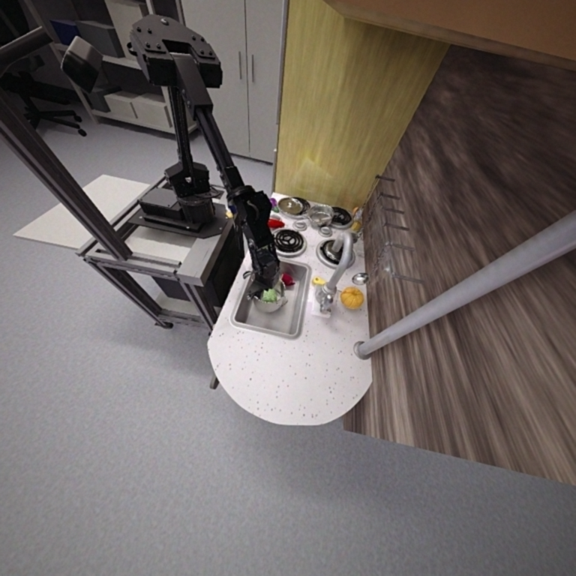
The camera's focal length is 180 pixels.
The camera is separated from the spot at (211, 178) by 172.4 centimeters.
The camera is separated from the tap spout at (347, 250) by 36.1 centimeters.
The silver pot at (325, 214) lies at roughly 70.9 centimeters from the camera.
Between the spot at (570, 365) and the spot at (144, 439), the one closer to the camera is the spot at (570, 365).
The camera's distance to the spot at (367, 401) comes out to 41.5 centimeters.
The spot at (486, 144) lies at roughly 27.0 centimeters from the camera.
The camera depth at the spot at (317, 538) is 63.0 centimeters.
